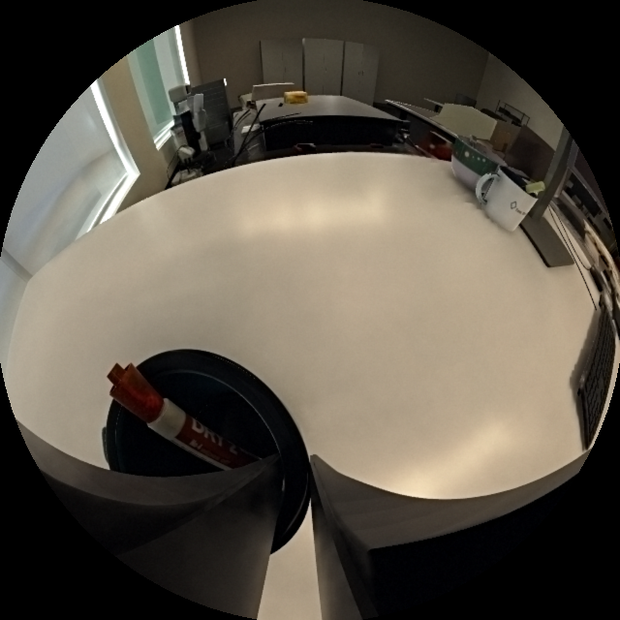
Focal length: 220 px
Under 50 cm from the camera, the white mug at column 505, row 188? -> yes
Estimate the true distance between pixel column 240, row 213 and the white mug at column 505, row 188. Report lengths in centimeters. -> 43.0 cm
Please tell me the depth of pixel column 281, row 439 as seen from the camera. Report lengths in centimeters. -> 6.9 cm
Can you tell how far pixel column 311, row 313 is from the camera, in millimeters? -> 193 mm
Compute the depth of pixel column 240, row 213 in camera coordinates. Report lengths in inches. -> 10.1 in
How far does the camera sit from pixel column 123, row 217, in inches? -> 11.1 in
